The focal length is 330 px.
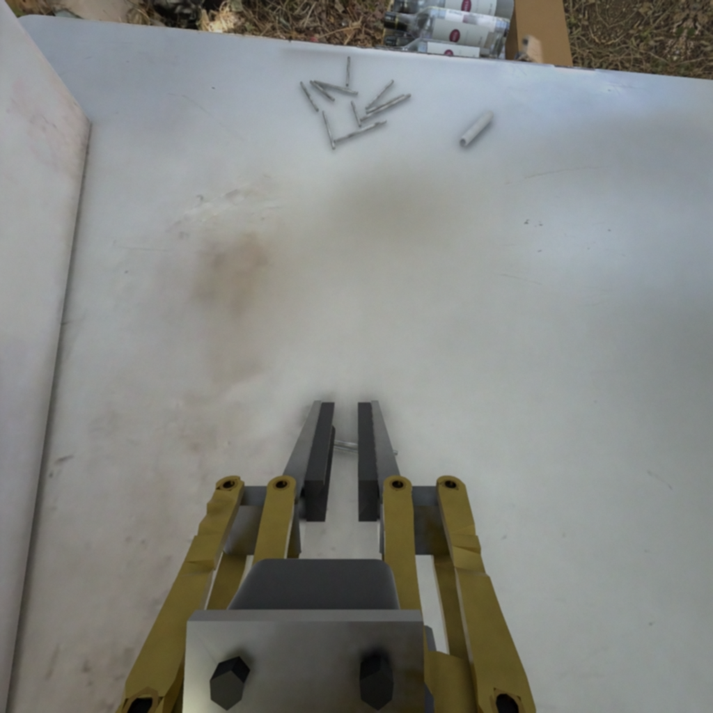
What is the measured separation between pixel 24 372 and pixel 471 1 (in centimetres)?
115.2

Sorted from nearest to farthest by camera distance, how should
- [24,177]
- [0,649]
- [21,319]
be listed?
[0,649]
[21,319]
[24,177]

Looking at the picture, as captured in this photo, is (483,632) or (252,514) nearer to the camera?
(483,632)

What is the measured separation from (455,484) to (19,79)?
14.41 inches

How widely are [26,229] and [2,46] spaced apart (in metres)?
0.122

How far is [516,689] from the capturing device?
62 millimetres

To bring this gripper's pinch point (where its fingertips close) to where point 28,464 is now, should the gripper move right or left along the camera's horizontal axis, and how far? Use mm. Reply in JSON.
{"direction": "left", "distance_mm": 176}

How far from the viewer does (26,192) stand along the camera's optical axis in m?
0.213

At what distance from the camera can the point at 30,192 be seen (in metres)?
0.216

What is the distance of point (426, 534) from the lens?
4.55 inches

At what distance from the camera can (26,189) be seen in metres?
0.213

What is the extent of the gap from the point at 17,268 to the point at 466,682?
0.936 ft

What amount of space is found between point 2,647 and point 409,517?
20.8cm

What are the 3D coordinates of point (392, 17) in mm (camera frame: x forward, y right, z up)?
(782, 85, 802)

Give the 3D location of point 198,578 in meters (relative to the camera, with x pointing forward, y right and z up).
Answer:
(0.082, -0.040, -0.055)

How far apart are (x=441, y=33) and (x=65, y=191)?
92.2 cm

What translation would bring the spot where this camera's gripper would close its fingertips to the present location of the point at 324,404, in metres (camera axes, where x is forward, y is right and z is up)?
(-0.005, -0.012, 0.009)

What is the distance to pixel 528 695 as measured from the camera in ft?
0.199

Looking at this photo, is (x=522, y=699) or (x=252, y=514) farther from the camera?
(x=252, y=514)

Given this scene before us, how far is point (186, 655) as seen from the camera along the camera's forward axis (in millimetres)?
37

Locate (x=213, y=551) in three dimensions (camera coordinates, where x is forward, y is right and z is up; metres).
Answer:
(0.090, -0.039, -0.053)

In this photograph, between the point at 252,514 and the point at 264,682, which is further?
the point at 252,514

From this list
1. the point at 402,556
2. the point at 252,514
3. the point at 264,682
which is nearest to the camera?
the point at 264,682

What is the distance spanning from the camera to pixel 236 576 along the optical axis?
0.112 metres

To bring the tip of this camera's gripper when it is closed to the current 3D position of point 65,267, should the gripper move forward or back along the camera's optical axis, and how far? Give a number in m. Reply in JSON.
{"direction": "forward", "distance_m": 0.045}

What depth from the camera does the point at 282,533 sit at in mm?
96

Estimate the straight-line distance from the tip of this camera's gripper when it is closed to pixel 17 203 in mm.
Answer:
243
